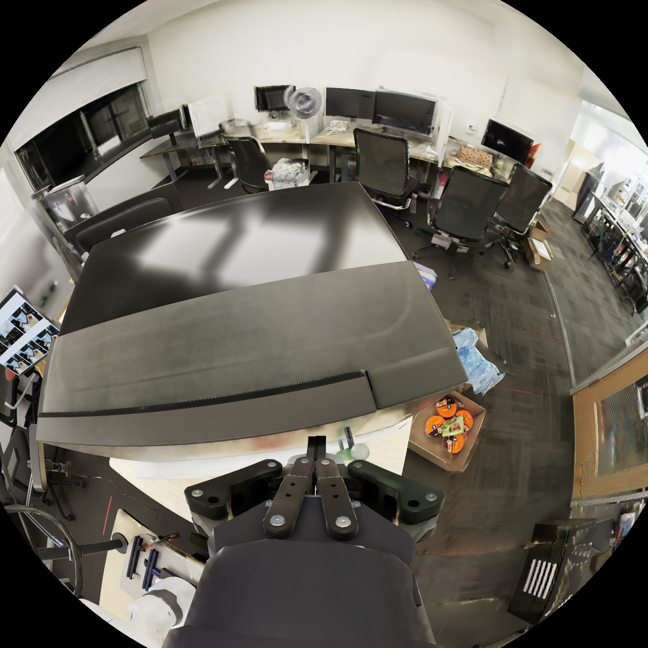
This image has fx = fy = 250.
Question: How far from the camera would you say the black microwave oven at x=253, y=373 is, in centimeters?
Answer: It's about 17.7 cm away.

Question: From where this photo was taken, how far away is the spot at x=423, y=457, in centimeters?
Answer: Maybe 130.0 cm.

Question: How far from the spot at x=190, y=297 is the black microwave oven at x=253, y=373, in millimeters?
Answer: Somewhere around 101 mm.

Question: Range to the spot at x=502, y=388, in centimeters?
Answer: About 150.6 cm from the camera.

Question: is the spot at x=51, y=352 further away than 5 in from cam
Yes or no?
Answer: Yes.

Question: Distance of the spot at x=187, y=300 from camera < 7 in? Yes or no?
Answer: No.

